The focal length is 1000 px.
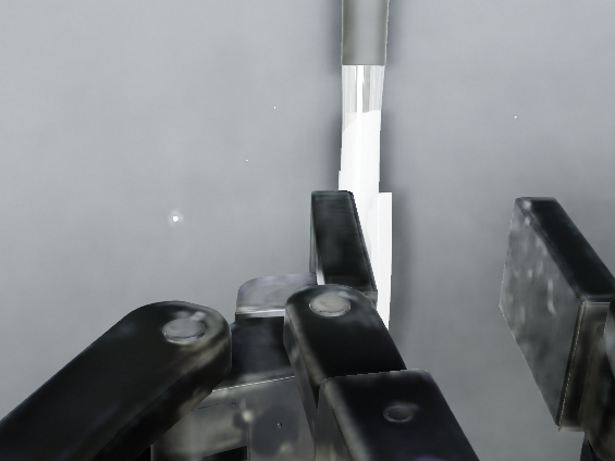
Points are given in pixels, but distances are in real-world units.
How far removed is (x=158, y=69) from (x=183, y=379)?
0.14 meters

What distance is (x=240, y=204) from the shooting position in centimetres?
24.2

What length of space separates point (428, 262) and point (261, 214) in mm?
43

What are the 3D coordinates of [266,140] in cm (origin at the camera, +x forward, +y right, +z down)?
(24.1, -1.0, -2.2)

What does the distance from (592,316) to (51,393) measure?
72 mm

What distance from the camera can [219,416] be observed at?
11.9cm

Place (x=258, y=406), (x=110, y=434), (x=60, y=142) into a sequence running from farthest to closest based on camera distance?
(x=60, y=142), (x=258, y=406), (x=110, y=434)

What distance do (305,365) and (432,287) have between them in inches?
5.44

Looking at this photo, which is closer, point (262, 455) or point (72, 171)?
point (262, 455)

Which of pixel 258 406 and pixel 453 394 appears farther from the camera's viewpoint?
pixel 453 394

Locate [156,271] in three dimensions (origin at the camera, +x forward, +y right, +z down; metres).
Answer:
(0.243, -0.037, 0.010)

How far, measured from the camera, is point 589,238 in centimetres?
25.0

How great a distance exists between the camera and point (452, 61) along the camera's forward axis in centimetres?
24.2

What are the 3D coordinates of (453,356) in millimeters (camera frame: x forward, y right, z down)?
(251, 36, 31)

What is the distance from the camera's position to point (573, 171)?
0.25 metres

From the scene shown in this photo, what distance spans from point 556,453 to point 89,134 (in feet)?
0.46

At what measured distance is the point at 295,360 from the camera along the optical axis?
0.12 metres

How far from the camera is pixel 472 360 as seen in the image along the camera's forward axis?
0.25 meters

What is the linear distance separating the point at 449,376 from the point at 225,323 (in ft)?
0.46

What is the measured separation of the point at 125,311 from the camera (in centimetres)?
24.4

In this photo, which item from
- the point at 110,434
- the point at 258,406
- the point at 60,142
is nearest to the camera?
the point at 110,434

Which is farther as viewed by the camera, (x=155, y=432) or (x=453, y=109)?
(x=453, y=109)

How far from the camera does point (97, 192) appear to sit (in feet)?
0.79
